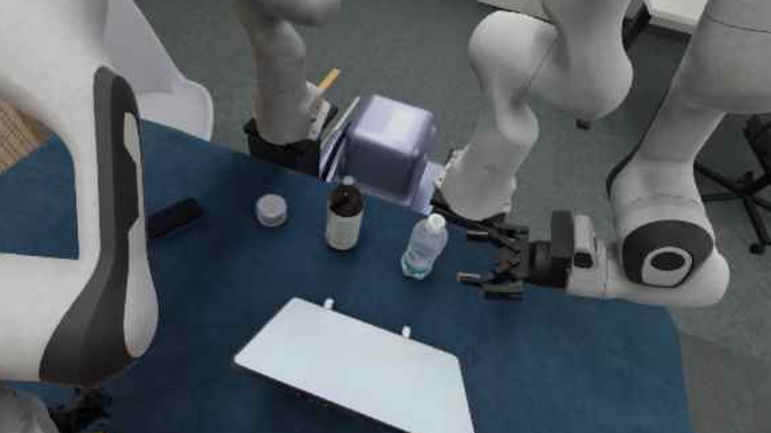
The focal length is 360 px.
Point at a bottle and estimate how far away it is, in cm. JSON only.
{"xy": [338, 225], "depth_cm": 64.6}
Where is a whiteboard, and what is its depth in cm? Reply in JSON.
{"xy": [398, 381], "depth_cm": 47.1}
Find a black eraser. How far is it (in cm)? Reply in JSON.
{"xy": [179, 223], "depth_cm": 69.7}
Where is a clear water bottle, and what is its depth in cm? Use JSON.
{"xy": [414, 260], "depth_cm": 65.2}
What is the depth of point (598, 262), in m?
0.509
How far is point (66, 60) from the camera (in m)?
0.265
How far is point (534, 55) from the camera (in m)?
0.541
